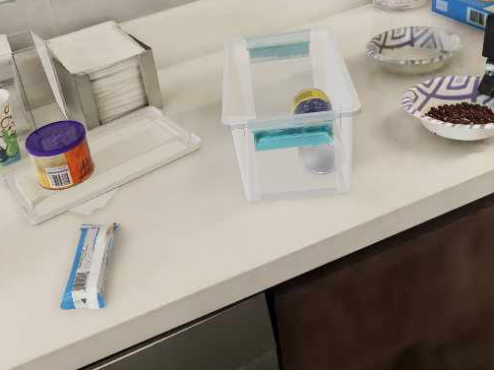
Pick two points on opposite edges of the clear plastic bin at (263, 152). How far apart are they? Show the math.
Real size ≈ 15.6 cm
Opposite edges: (221, 121), (361, 105)
Size in the image = √((361 − 221)² + (121 − 105)²) = 141 px
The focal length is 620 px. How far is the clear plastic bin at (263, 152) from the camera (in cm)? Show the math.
Depth = focal length × real size ÷ size in the image = 620 × 15.6 ÷ 141 = 68.6 cm
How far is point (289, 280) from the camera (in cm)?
73.8
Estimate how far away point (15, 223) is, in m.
0.830
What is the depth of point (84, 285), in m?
0.673
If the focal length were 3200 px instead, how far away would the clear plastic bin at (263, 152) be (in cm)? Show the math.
Depth = focal length × real size ÷ size in the image = 3200 × 15.6 ÷ 141 = 354.0 cm
